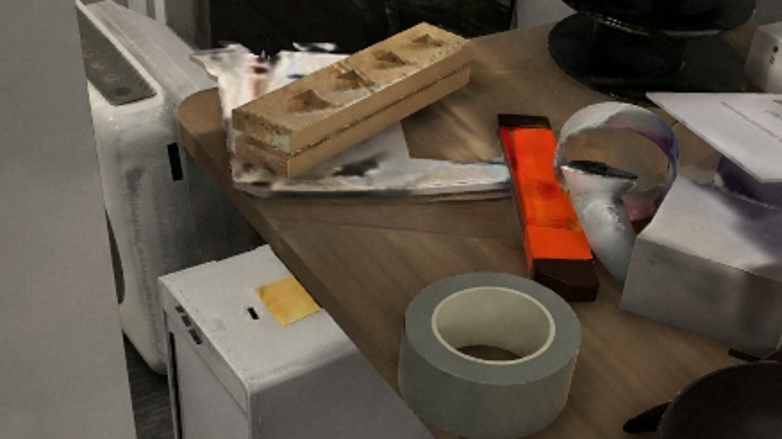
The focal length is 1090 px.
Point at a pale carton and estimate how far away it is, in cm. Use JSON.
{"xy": [695, 257], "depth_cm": 72.7}
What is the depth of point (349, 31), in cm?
144.3
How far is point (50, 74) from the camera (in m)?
0.438
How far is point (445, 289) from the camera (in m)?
0.688
